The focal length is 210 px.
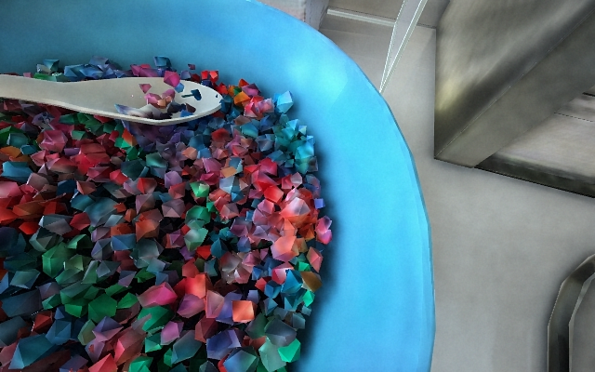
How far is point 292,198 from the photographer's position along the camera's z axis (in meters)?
0.07

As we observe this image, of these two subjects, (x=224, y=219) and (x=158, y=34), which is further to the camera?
(x=158, y=34)

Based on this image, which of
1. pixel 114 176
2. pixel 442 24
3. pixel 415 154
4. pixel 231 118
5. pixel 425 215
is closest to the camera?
pixel 425 215

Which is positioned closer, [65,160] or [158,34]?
[65,160]

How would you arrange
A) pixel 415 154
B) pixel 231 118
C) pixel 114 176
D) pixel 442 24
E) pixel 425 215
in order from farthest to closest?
pixel 442 24
pixel 415 154
pixel 231 118
pixel 114 176
pixel 425 215

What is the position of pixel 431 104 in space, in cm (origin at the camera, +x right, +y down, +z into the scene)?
(9.8, -5.9, 15.2)

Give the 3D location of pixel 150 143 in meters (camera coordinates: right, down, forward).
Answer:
(-0.054, -0.016, 0.077)

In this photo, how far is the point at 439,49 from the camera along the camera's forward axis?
0.17m

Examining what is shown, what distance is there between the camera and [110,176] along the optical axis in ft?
0.22

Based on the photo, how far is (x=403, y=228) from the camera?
47 mm

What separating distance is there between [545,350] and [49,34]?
0.24m

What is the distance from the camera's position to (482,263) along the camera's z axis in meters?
0.10

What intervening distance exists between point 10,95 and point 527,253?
0.21 metres

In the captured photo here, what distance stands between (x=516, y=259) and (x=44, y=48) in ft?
0.77

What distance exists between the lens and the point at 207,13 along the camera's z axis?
0.09 m

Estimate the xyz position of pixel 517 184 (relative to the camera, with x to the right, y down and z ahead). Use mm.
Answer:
(130, -1, 124)

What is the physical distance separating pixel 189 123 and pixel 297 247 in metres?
0.06

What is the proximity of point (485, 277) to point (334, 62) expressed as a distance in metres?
0.12

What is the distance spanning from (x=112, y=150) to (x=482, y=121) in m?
0.16

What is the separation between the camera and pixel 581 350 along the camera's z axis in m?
0.09

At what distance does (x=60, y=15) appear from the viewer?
8.5 centimetres

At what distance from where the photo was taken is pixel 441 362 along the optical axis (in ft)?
0.28

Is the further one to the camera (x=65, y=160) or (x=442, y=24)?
(x=442, y=24)
